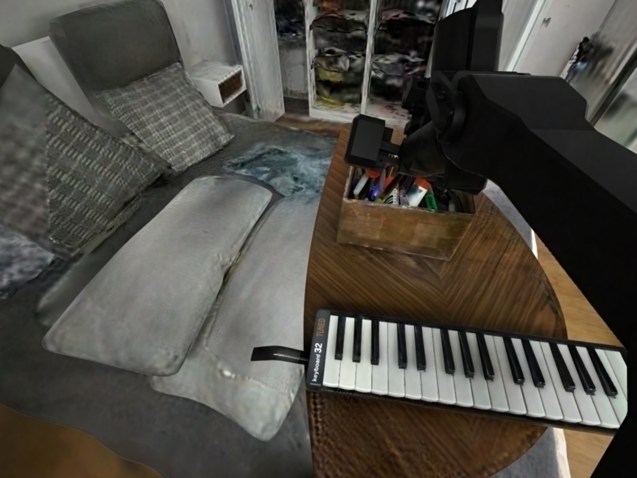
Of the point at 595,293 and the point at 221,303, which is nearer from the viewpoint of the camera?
the point at 595,293

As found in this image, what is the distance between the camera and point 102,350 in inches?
24.53

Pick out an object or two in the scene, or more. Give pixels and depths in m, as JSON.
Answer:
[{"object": "light gray pillow", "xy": [163, 267], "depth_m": 0.727}, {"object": "plaid cushion", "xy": [164, 93], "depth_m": 1.398}, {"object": "patterned cushion", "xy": [59, 193], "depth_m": 0.960}, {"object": "brown cardboard box", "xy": [398, 226], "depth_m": 0.455}]

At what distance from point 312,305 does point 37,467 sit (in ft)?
4.752

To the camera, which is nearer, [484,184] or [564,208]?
[564,208]

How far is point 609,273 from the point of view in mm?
102

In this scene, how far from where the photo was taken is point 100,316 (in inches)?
25.75

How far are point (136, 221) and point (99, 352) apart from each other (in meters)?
0.747

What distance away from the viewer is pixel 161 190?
1348 mm

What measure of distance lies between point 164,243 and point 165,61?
4.504 feet

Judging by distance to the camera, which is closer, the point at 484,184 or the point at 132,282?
the point at 484,184

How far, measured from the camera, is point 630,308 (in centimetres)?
9.4

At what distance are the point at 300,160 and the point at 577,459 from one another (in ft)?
5.405

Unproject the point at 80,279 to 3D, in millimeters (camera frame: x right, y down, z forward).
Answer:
(-876, 149, 1061)

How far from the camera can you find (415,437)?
0.334m

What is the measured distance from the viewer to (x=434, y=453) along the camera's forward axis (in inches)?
12.79

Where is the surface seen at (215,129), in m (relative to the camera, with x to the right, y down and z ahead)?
(-0.542, -0.577, 1.524)

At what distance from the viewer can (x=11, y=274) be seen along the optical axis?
101.3 cm
